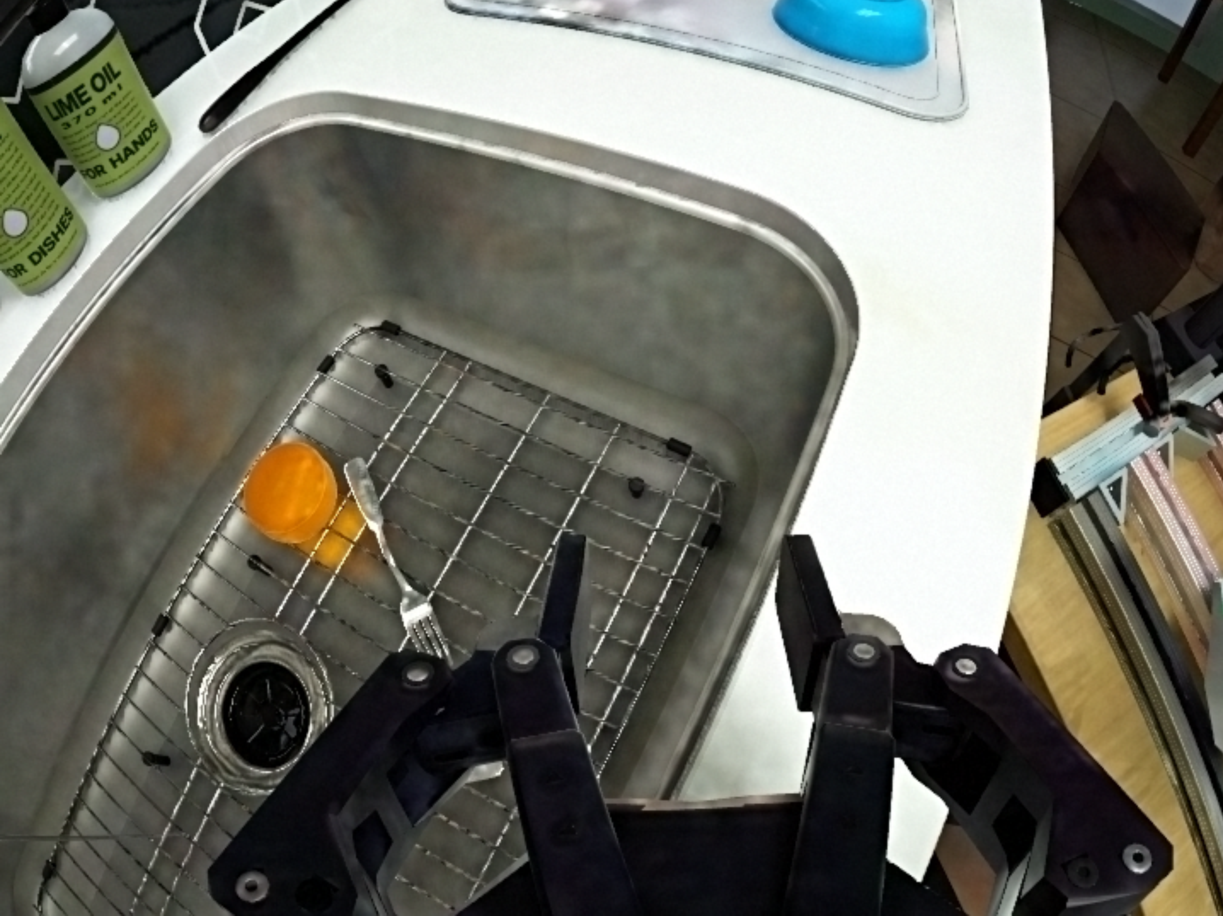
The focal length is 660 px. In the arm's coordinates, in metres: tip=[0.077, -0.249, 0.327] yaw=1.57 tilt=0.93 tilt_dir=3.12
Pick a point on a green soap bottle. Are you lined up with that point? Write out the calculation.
Green soap bottle: pixel (126, 120)
Where the gripper would land if lowered vertically: (655, 683)
Offset right in the image ~ -0.338 m
Offset up in the image ~ 0.261 m
Image right, in the arm's axes = (cos(yaw), sin(yaw)) = (cos(1.57), sin(1.57)) = (0.001, 1.000)
Image up, in the arm's axes = (-sin(yaw), cos(yaw)) = (-1.000, 0.001)
Move = offset right * image right + offset up * image up = -0.338 * (0.001, 1.000) + 0.261 * (-1.000, 0.001) = (-0.261, -0.338) m
Goal = tip + move = (0.077, -0.249) + (-0.261, -0.338) = (-0.184, -0.587) m
Length of the move = sqrt((-0.261)**2 + (-0.338)**2) = 0.427 m
Lined up (within 0.02 m)? 0.427 >= 0.02, so no
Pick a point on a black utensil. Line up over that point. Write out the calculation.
Black utensil: pixel (241, 85)
Where the gripper would land if lowered vertically: (655, 683)
Offset right in the image ~ -0.292 m
Offset up in the image ~ 0.328 m
Image right, in the arm's axes = (cos(yaw), sin(yaw)) = (cos(1.57), sin(1.57)) = (0.001, 1.000)
Image up, in the arm's axes = (-sin(yaw), cos(yaw)) = (-1.000, 0.001)
Move = offset right * image right + offset up * image up = -0.292 * (0.001, 1.000) + 0.328 * (-1.000, 0.001) = (-0.328, -0.292) m
Goal = tip + move = (0.077, -0.249) + (-0.328, -0.292) = (-0.251, -0.541) m
Length of the move = sqrt((-0.328)**2 + (-0.292)**2) = 0.439 m
Lined up before moving (within 0.02 m)? 0.439 >= 0.02, so no
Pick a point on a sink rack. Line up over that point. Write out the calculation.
Sink rack: pixel (671, 445)
Where the gripper would land if lowered vertically: (655, 683)
Offset right in the image ~ 0.013 m
Offset up in the image ~ 0.171 m
Image right, in the arm's axes = (cos(yaw), sin(yaw)) = (cos(1.57), sin(1.57)) = (0.001, 1.000)
Image up, in the arm's axes = (-sin(yaw), cos(yaw)) = (-1.000, 0.001)
Move = offset right * image right + offset up * image up = 0.013 * (0.001, 1.000) + 0.171 * (-1.000, 0.001) = (-0.171, 0.013) m
Goal = tip + move = (0.077, -0.249) + (-0.171, 0.013) = (-0.094, -0.236) m
Length of the move = sqrt((-0.171)**2 + 0.013**2) = 0.171 m
Lined up before moving (within 0.02 m)? 0.171 >= 0.02, so no
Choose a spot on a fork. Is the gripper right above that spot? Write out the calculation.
Fork: pixel (372, 515)
Where the gripper would land if lowered vertically: (655, 683)
Offset right in the image ~ -0.205 m
Offset up in the image ~ 0.108 m
Image right, in the arm's axes = (cos(yaw), sin(yaw)) = (cos(1.57), sin(1.57)) = (0.001, 1.000)
Image up, in the arm's axes = (-sin(yaw), cos(yaw)) = (-1.000, 0.001)
Move = offset right * image right + offset up * image up = -0.205 * (0.001, 1.000) + 0.108 * (-1.000, 0.001) = (-0.108, -0.205) m
Goal = tip + move = (0.077, -0.249) + (-0.108, -0.205) = (-0.031, -0.454) m
Length of the move = sqrt((-0.108)**2 + (-0.205)**2) = 0.232 m
Lined up (within 0.02 m)? 0.232 >= 0.02, so no
